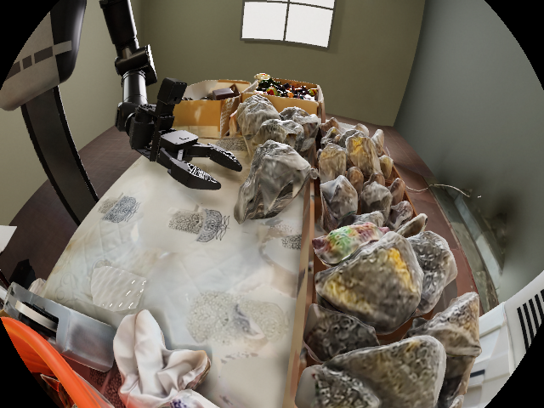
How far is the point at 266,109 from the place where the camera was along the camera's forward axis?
434 mm

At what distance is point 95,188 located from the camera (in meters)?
1.430

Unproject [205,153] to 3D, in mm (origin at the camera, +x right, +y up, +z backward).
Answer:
(-141, 107, -406)

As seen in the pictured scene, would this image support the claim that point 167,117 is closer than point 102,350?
No

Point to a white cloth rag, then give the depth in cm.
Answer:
(150,365), 14.6 cm

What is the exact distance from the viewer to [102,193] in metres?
1.390

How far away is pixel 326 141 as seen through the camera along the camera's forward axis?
462 mm

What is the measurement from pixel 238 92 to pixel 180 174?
69.2 cm

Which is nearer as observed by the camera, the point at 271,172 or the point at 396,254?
the point at 396,254

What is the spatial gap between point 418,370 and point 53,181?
0.936 m

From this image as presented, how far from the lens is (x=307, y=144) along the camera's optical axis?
482 millimetres

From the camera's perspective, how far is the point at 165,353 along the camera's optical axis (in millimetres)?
170

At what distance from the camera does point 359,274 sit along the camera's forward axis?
16.6 cm

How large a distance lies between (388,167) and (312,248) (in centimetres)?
30.9

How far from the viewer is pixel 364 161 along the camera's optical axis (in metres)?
0.380

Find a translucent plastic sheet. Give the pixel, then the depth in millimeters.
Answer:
(112,295), 224 millimeters

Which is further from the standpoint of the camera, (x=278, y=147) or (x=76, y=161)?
(x=76, y=161)

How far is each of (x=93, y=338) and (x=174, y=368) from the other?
115 mm

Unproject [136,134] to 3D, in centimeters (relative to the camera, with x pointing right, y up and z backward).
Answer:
(-28.5, 14.6, -34.4)
